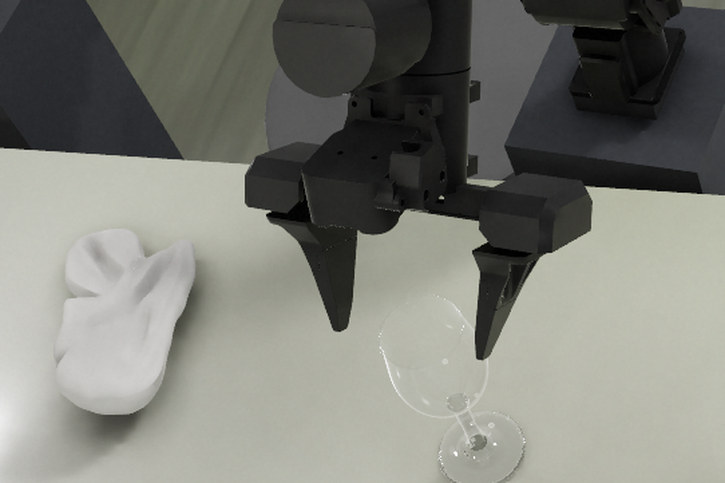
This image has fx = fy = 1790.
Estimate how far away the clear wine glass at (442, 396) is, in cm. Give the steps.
Physical size ~ 4.7 cm
Opposite edges: (414, 410), (488, 374)
Apparent size = sqrt((488 - 414)**2 + (410 - 374)**2) = 82 px
Depth = focal length * physical size / apparent size = 1790 * 4.7 / 82 = 102.6 cm
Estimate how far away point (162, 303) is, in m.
1.228
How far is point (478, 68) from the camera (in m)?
1.664
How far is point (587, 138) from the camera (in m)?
1.227
